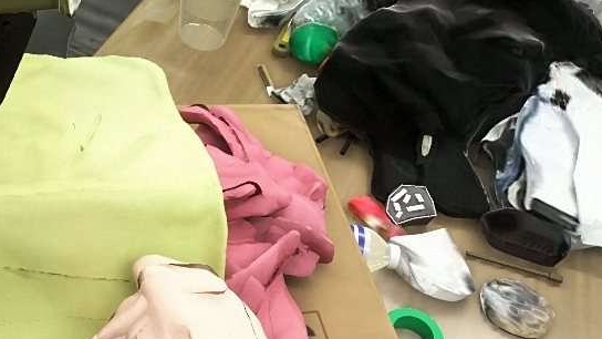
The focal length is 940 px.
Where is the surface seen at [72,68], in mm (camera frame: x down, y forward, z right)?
(-62, 567, -139)

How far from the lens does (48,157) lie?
0.51 m

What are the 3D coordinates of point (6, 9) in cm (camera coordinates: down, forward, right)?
(-5.6, 32.6, -10.3)

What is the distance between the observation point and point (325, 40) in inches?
49.95

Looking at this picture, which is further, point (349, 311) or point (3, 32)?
point (349, 311)

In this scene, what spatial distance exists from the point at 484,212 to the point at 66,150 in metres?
0.71

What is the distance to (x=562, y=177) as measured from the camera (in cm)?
118.4

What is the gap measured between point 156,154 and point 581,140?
822 mm

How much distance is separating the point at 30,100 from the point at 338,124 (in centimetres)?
64.6

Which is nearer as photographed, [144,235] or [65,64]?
[144,235]

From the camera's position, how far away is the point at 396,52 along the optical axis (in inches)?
46.37

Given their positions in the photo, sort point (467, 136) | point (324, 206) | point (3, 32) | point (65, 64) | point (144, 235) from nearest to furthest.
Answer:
point (3, 32), point (144, 235), point (65, 64), point (324, 206), point (467, 136)

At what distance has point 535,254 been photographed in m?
1.10

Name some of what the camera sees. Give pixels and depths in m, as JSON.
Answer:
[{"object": "black clothing", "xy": [458, 39], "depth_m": 1.246}]

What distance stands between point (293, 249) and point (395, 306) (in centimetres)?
43.8

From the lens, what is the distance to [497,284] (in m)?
1.07

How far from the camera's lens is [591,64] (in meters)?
1.29

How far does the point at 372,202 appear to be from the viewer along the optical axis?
1111 mm
